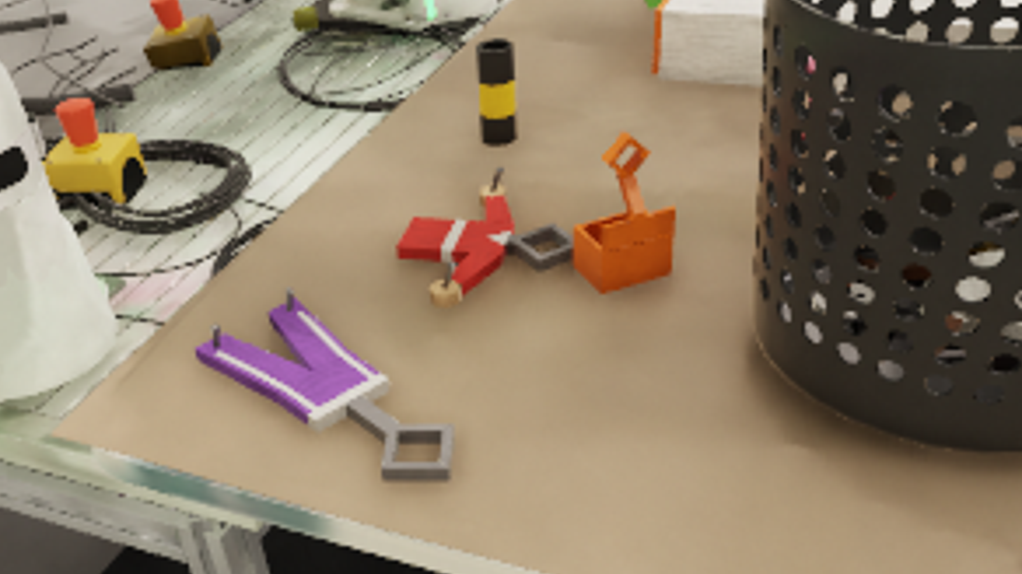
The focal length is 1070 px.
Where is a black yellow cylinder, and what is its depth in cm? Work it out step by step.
Location: (498, 50)
Edge pixels: (494, 39), (499, 146)
Span in the image = sqrt((499 - 494)**2 + (146 - 39)**2) = 107 px
Actual span ~ 7.4 cm
Depth = focal length * actual span / span in the image = 1070 * 7.4 / 107 = 74.0 cm
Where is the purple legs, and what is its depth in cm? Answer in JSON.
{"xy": [330, 376], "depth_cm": 56.9}
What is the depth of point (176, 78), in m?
1.368
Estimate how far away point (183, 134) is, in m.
1.224
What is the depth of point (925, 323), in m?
0.443
